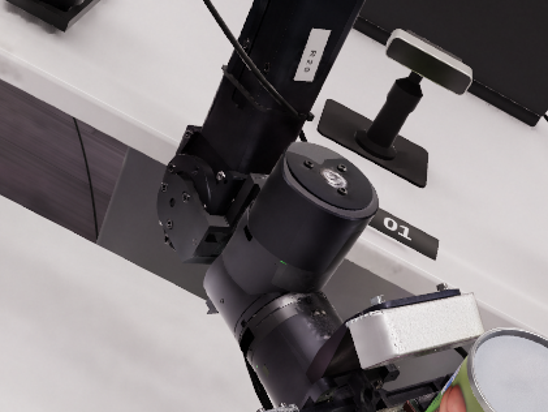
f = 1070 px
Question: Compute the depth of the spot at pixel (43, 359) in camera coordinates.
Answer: 68.1 centimetres

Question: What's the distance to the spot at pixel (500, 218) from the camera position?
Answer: 97.3 centimetres

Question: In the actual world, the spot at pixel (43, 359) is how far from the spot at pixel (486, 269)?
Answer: 37.5 centimetres

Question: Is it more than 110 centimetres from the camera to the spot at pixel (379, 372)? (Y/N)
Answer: N

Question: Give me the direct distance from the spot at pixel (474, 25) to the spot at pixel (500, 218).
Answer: 28.9 centimetres

